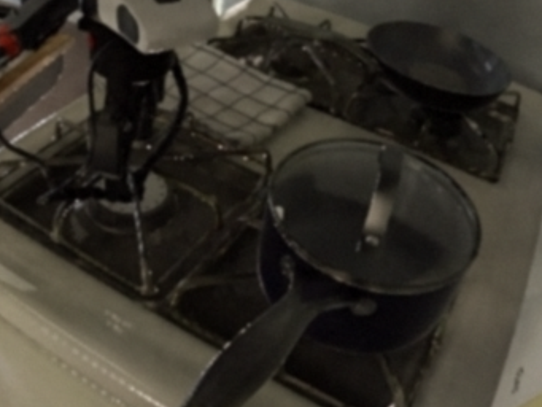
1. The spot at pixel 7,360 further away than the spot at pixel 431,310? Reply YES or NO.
YES
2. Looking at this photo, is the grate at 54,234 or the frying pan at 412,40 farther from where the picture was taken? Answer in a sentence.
Of the grate at 54,234 and the frying pan at 412,40, the one with the larger depth is the frying pan.
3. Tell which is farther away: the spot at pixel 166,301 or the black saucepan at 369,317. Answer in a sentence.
Of the spot at pixel 166,301 and the black saucepan at 369,317, the camera is farther from the spot at pixel 166,301.
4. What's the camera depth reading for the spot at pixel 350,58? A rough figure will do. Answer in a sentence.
Looking through the camera, the spot at pixel 350,58 is about 84 cm away.
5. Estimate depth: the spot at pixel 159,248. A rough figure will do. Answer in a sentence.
From the lens, the spot at pixel 159,248 is about 58 cm away.
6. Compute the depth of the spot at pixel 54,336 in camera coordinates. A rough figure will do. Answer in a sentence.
In camera coordinates, the spot at pixel 54,336 has a depth of 46 cm.
